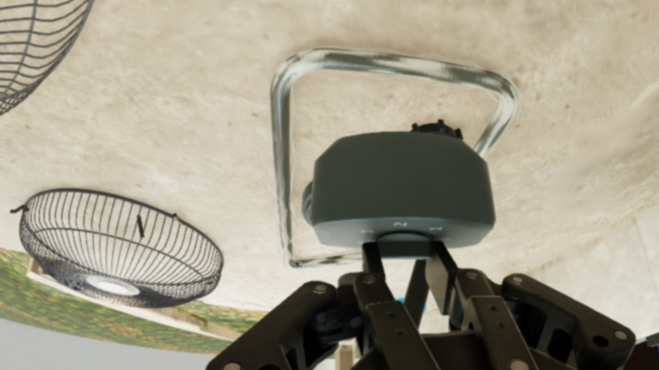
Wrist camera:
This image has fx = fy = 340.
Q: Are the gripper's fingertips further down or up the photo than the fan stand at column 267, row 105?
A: down
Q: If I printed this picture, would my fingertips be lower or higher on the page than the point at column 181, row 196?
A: lower
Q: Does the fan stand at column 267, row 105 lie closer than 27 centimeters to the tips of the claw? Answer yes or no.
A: yes
